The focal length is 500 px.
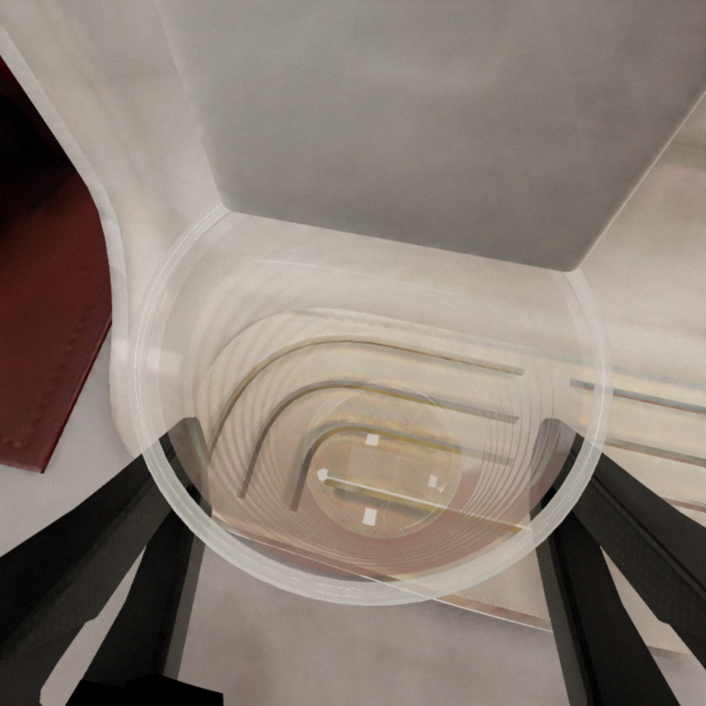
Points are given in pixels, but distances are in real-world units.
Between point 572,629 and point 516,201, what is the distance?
8.1 cm

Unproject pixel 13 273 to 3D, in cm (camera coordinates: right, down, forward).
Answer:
(-14.0, -3.3, 20.8)

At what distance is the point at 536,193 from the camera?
0.160 feet

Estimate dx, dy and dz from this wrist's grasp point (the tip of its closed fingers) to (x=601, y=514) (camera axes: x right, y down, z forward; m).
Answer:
(0.037, 0.006, -0.030)

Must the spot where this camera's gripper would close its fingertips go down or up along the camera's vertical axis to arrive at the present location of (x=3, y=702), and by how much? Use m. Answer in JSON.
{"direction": "down", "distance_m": 0.017}

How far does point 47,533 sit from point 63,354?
141 mm

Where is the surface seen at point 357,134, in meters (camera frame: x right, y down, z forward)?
(0.000, -0.020, 0.047)

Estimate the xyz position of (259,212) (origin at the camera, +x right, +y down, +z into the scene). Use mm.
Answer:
(-11, -17, 61)

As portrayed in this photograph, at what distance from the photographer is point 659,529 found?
0.072 m

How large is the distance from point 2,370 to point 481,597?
0.605 ft

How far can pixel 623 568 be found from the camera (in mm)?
75

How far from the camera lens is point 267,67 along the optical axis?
43 mm

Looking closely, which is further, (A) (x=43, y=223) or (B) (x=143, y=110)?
(A) (x=43, y=223)

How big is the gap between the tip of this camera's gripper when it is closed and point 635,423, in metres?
0.091

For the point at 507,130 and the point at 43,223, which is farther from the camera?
the point at 43,223

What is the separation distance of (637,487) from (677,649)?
7.8cm

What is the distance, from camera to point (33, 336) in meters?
0.196

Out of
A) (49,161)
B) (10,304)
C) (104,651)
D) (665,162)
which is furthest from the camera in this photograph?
(49,161)

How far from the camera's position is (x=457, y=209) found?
0.053 metres

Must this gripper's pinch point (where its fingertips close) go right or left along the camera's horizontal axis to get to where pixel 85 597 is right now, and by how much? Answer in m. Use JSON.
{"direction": "left", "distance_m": 0.037}

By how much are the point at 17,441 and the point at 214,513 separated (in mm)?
90

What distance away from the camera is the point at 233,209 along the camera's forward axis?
0.061 meters

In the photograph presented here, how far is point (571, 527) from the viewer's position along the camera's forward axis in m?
0.101

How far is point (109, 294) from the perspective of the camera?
20.4 cm

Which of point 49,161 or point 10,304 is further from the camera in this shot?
point 49,161

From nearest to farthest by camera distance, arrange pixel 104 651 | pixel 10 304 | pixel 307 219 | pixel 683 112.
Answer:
pixel 683 112 → pixel 307 219 → pixel 104 651 → pixel 10 304
